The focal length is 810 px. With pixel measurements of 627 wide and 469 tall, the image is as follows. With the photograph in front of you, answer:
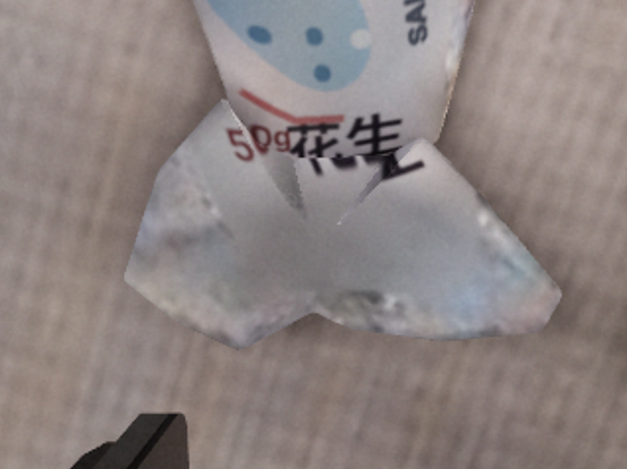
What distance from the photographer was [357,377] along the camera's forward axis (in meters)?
0.269

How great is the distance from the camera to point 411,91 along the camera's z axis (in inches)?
8.81

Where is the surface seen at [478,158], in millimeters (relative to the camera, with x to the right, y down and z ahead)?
(52, -24, 247)

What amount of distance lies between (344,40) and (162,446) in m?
0.122

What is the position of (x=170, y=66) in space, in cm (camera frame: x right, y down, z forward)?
(-4.2, -5.1, 25.1)

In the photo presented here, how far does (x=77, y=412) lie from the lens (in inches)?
11.07

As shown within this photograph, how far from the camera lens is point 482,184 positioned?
24.9cm

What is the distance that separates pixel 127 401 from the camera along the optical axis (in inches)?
10.96

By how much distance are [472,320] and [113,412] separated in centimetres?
12.7

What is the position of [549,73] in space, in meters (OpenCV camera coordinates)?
(0.072, -0.049, 0.239)

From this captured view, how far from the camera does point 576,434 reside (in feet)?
0.873

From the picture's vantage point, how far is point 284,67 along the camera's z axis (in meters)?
0.220

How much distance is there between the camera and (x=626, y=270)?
0.823ft

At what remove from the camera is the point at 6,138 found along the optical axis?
26.1 cm
